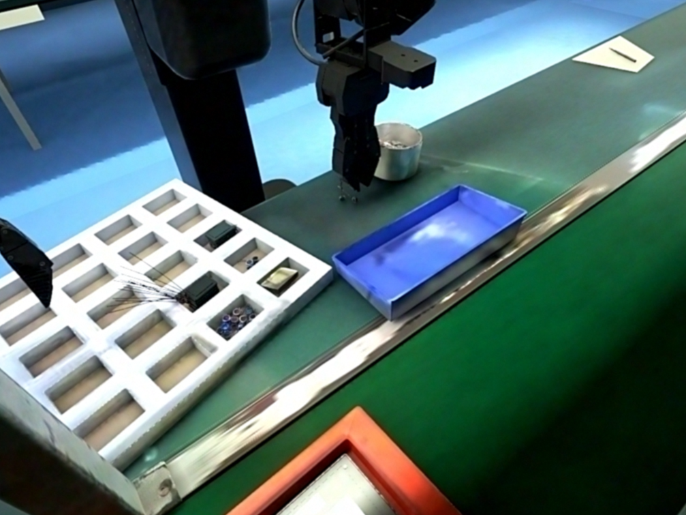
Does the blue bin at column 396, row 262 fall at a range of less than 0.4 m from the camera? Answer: No
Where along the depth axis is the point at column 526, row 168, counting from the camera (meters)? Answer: 0.75 m
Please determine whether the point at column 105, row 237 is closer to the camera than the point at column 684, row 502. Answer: No
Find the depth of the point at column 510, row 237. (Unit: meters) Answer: 0.62 m
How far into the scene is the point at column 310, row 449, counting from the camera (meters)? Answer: 0.42 m
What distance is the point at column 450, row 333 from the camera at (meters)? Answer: 0.54 m
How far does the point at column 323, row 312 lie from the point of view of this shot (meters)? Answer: 0.56 m
